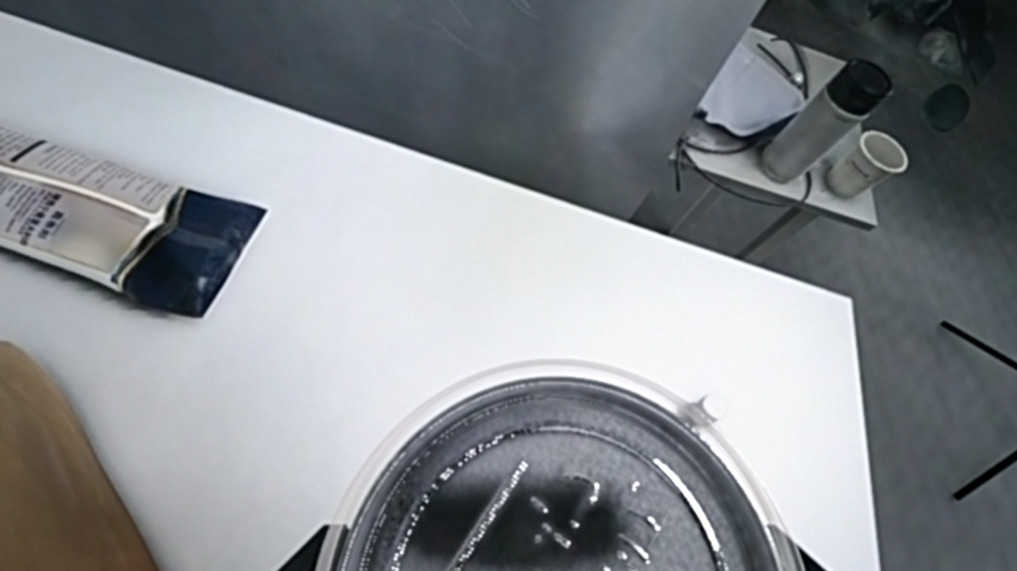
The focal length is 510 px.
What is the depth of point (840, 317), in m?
0.51
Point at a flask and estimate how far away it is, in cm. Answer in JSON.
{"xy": [866, 87], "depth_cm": 64.6}
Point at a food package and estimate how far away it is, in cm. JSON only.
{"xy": [62, 208], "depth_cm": 36.6}
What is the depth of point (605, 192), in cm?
81.3
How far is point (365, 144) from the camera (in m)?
0.48
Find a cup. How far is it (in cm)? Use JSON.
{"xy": [876, 160], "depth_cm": 79.4}
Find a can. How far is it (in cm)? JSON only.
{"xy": [497, 566], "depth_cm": 7.5}
